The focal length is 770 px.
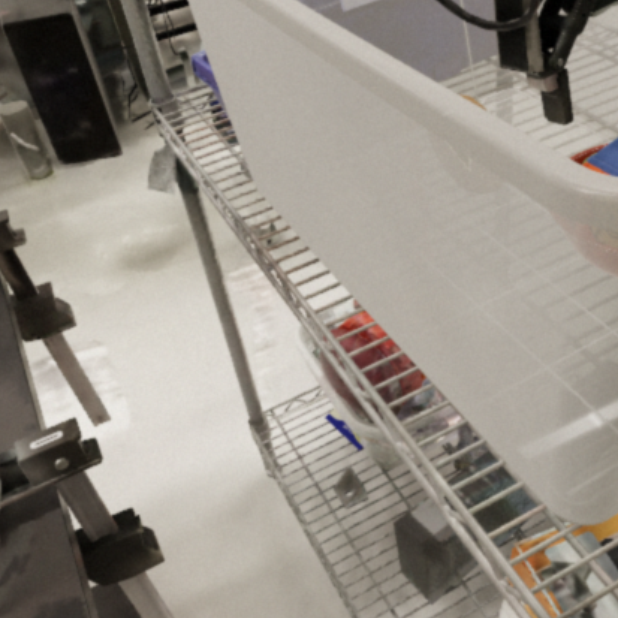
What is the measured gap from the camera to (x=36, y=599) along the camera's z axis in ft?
1.353

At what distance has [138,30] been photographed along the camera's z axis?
86.7 centimetres

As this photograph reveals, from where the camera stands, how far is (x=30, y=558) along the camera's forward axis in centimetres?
43.2

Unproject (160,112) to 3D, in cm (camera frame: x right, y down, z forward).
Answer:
(-17.4, -23.2, 92.7)

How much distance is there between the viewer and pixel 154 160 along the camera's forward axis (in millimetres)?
972

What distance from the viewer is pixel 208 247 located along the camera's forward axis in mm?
1061

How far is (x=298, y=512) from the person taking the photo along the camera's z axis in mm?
1156

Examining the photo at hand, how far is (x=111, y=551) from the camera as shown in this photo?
0.492 metres

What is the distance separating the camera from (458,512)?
44.7 cm

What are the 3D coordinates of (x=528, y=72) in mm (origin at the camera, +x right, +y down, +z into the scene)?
(139, -149, 479)

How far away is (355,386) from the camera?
1.851 ft

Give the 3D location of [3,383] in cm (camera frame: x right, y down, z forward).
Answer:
(-21.1, 5.2, 54.6)
